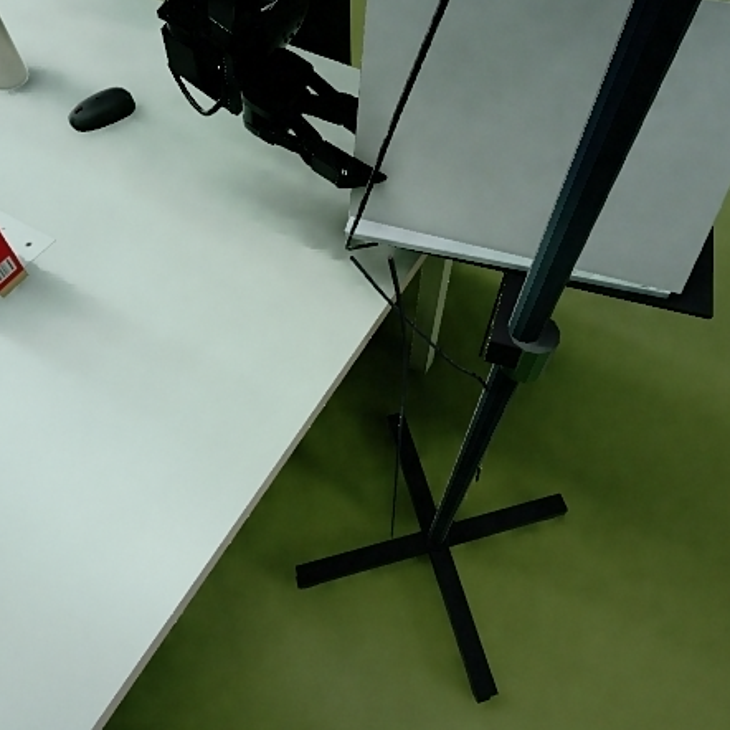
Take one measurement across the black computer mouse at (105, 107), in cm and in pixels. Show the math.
Actual size ≈ 10.8 cm
Endpoints: (70, 125), (131, 94)
Size in the image = sqrt((131 - 70)^2 + (125 - 94)^2) = 68 px
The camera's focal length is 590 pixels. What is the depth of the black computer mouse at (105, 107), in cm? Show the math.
Depth = focal length * actual size / size in the image = 590 * 10.8 / 68 = 93.7 cm
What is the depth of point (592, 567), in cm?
129.6
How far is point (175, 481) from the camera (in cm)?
62.8
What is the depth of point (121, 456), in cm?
64.3
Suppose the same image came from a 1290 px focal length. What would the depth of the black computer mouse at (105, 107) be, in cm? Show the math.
Depth = focal length * actual size / size in the image = 1290 * 10.8 / 68 = 204.9 cm
